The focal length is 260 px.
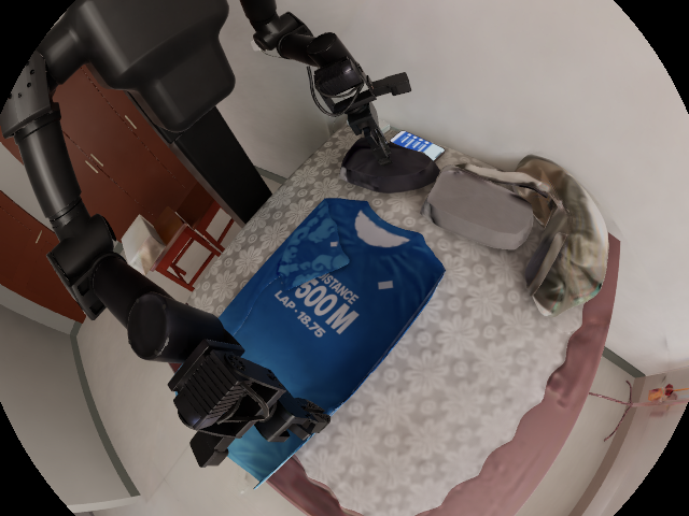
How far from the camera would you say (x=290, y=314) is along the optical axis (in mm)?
559

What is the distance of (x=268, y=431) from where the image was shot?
0.860ft

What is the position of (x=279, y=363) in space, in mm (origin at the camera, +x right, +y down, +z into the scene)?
(-141, 230, 513)

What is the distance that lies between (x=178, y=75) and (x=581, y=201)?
0.868 m

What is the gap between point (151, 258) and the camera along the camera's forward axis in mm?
1187

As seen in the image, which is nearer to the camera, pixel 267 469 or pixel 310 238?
pixel 267 469

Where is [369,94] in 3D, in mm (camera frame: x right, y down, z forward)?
(52, -337, 453)

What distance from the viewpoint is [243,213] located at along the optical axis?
0.808m

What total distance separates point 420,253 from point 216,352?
1.511ft

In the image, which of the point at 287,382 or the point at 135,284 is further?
the point at 287,382

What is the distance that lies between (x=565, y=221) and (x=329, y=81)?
1.896 ft

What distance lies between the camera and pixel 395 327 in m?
0.501

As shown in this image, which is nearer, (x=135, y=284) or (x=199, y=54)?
(x=135, y=284)

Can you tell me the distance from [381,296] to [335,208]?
269 mm

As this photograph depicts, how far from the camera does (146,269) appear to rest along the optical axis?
1185 millimetres

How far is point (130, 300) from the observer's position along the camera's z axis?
23.1 cm

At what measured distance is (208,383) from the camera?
0.208 metres
